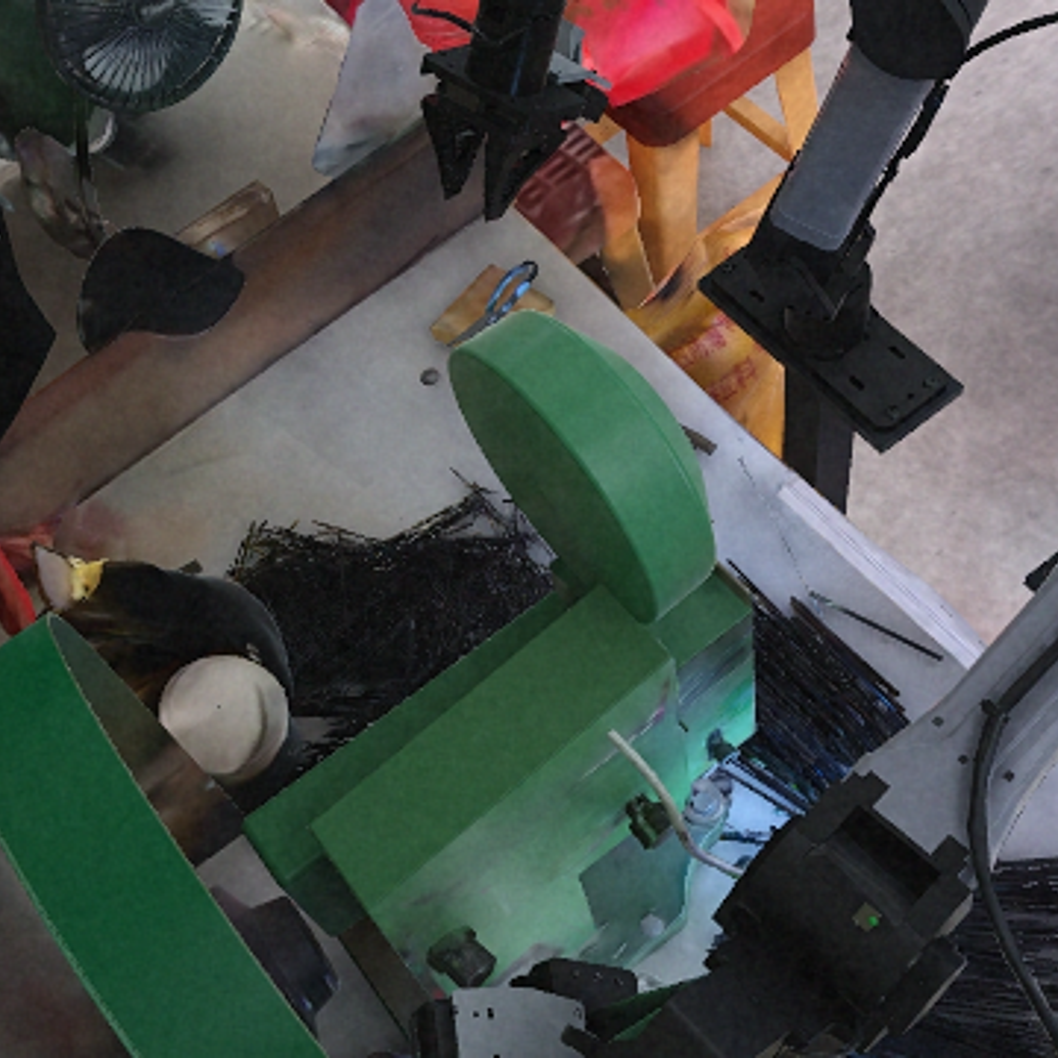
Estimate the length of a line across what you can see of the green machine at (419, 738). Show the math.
Actual span ~ 32.6 cm
Endpoints: (70, 966), (716, 546)
Span in the image = sqrt((716 - 70)**2 + (966 - 546)**2) = 771 px
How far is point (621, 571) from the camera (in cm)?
70.4
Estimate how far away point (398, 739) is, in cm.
80.3
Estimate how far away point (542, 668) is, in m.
0.74
